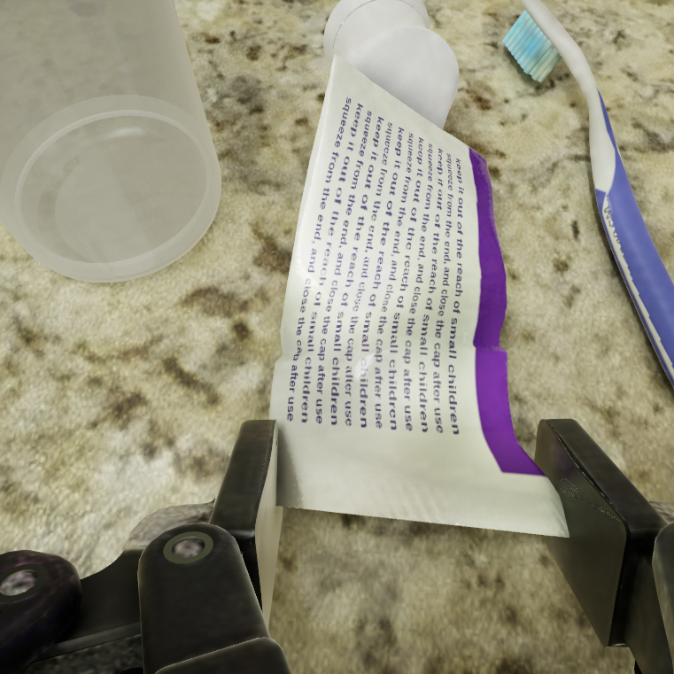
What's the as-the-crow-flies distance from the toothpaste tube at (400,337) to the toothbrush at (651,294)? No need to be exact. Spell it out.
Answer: eight centimetres
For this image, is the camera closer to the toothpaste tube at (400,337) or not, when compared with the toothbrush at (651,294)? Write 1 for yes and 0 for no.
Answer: 1
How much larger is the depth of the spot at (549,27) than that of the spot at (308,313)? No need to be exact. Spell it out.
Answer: five centimetres
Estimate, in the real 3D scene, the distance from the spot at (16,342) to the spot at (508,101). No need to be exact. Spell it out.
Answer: seventeen centimetres
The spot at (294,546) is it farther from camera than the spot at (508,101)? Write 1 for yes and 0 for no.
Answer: 0
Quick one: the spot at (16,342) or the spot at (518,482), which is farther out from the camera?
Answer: the spot at (16,342)
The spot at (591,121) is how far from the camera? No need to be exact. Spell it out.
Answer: seventeen centimetres
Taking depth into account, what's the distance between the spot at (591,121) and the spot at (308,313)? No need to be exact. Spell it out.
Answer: eleven centimetres
